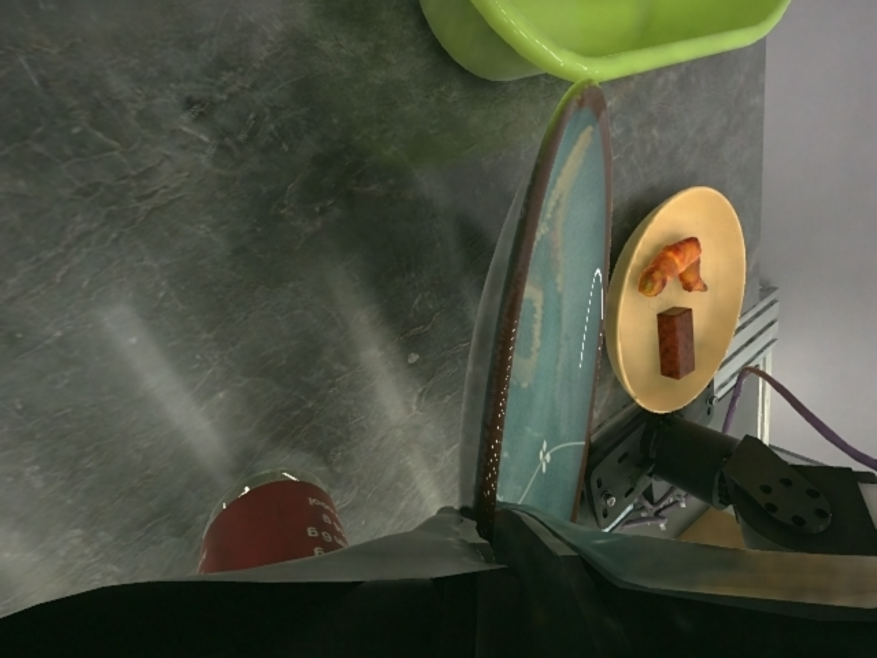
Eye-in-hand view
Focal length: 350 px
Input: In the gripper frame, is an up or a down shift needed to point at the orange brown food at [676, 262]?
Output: up
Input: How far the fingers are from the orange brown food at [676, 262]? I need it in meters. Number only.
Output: 0.308
